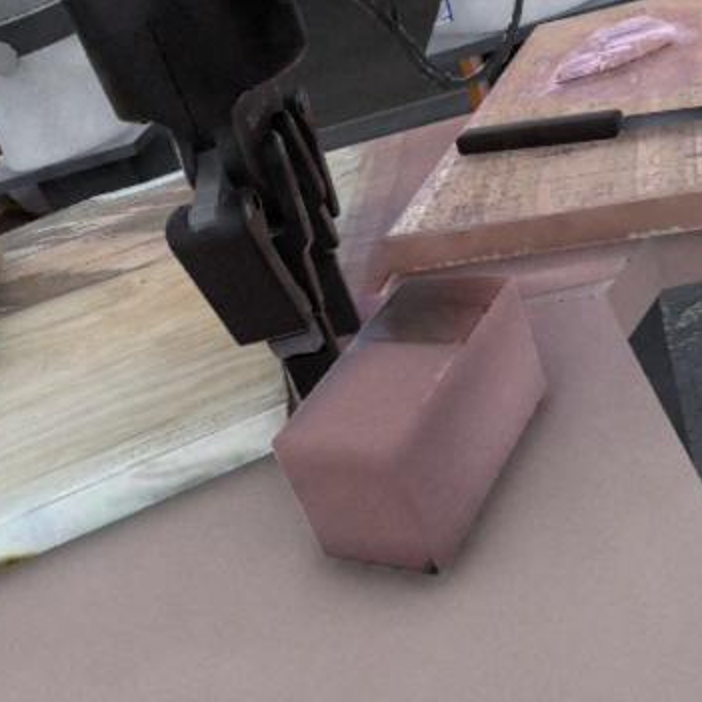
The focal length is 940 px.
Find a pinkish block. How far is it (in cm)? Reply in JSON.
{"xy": [417, 395], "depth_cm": 27.6}
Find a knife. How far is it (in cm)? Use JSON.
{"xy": [615, 117], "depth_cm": 48.1}
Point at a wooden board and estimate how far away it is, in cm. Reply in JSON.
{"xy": [435, 229], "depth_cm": 45.8}
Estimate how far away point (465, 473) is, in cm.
29.1
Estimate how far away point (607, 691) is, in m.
0.230
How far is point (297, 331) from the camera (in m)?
0.327
